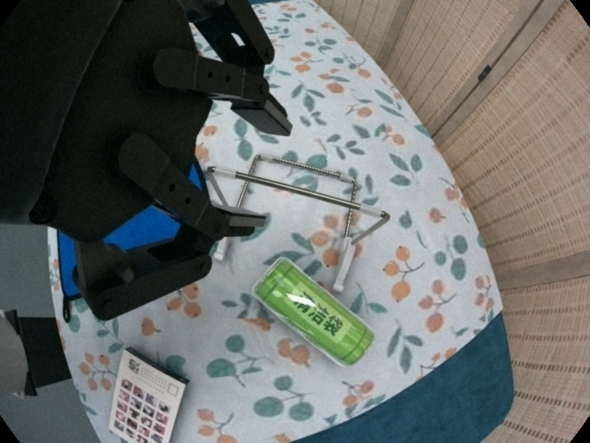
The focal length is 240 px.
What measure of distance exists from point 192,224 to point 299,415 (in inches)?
11.49

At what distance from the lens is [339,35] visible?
453 millimetres

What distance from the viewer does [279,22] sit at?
45.5cm

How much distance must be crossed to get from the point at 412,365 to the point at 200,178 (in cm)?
39.1

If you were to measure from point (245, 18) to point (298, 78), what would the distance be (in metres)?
0.364

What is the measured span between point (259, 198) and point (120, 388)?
1.079 feet

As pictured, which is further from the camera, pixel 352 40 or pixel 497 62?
pixel 352 40

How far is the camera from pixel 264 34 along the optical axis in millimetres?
88

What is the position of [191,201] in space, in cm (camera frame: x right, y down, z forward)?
(-3.6, -0.7, 8.0)

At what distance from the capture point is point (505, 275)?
0.477 meters

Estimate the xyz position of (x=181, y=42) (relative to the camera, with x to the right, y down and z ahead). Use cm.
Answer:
(-3.7, -5.8, 5.8)

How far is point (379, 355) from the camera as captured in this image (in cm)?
26.7

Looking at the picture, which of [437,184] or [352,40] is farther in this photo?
[352,40]

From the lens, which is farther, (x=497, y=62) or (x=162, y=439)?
(x=497, y=62)

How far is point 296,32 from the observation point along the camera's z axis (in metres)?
0.443

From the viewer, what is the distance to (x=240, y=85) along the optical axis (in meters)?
0.082

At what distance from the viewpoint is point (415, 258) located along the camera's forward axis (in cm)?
30.8

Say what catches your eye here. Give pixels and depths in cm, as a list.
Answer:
- silver wire stand (343, 264): 27.8 cm
- green cylinder (339, 326): 22.3 cm
